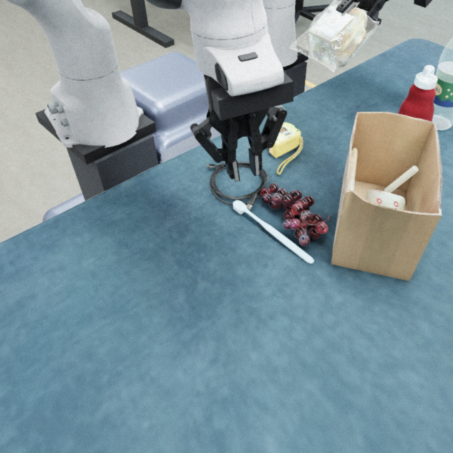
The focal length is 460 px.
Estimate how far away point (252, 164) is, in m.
0.681
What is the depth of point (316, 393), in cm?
62.2
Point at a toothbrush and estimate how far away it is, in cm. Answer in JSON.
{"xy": [239, 204], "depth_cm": 84.4}
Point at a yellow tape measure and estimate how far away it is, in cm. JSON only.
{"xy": [286, 138], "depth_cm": 95.1}
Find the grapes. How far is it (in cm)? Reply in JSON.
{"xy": [310, 220], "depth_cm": 81.3}
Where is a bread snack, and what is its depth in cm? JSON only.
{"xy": [336, 36], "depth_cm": 79.1}
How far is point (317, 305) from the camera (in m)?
0.718
